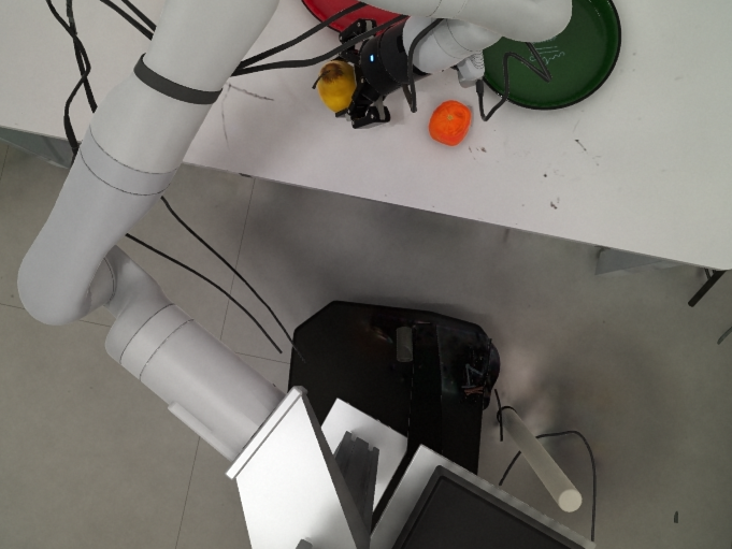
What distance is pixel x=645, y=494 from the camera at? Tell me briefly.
The distance from the camera to pixel x=645, y=494 is 5.0ft.
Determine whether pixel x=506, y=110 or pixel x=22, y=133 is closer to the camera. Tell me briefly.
Between pixel x=506, y=110 and pixel x=22, y=133, the one closer to the camera is pixel x=506, y=110.
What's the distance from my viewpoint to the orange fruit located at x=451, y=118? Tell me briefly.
The camera is separated from the orange fruit located at x=451, y=118 by 3.2ft.
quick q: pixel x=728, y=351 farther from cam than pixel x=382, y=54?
Yes
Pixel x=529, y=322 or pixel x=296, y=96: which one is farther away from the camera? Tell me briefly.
Of pixel x=529, y=322 and pixel x=296, y=96, the camera is farther from pixel x=529, y=322.
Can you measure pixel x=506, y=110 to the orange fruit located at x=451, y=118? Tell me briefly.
Going straight from pixel x=506, y=110 to the orange fruit located at x=451, y=118 covers 0.3ft.
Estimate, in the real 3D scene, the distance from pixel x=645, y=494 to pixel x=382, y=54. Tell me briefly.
Pixel x=645, y=494 and pixel x=382, y=54 sit about 4.0ft from each other.
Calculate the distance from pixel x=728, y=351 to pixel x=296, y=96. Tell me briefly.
The distance from pixel x=728, y=351 to pixel x=296, y=96 is 3.8ft.
